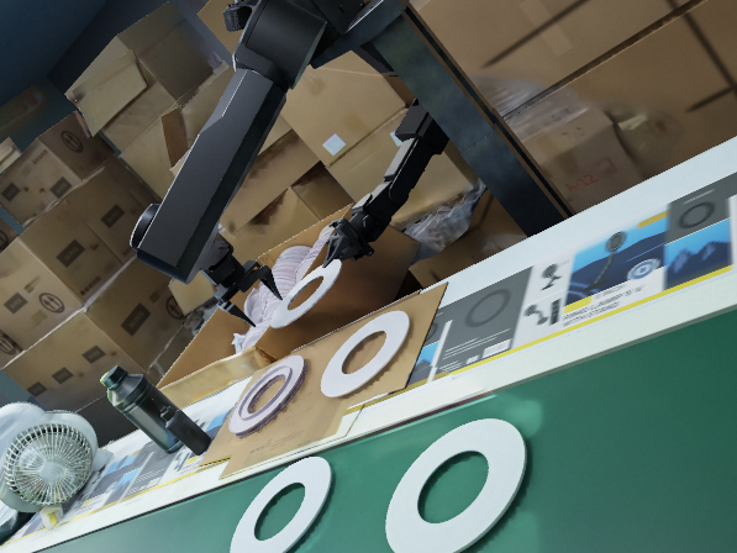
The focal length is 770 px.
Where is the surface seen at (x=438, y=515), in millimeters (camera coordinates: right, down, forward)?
(80, 272, 878)

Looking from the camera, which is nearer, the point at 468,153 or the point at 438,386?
the point at 438,386

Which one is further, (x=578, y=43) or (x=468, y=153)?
(x=578, y=43)

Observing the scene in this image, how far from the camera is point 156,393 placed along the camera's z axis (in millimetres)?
1626

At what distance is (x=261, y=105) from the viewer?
116.5cm

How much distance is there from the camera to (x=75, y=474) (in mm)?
1839

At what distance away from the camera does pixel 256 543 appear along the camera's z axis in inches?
43.08

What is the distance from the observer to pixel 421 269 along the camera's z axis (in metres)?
2.691

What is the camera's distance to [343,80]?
227.9cm

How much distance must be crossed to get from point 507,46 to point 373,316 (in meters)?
1.087

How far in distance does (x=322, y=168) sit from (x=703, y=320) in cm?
210.6

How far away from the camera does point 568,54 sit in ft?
6.963

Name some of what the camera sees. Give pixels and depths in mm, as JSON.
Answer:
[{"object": "white desk fan", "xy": [54, 468], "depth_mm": 1801}, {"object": "white ring", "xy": [510, 442], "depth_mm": 873}]

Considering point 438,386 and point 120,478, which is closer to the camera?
point 438,386

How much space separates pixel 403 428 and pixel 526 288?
0.272 meters

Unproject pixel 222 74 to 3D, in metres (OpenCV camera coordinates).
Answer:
(-0.536, -0.742, 2.784)

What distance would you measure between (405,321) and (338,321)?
19.11 inches

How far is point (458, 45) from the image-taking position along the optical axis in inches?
86.80
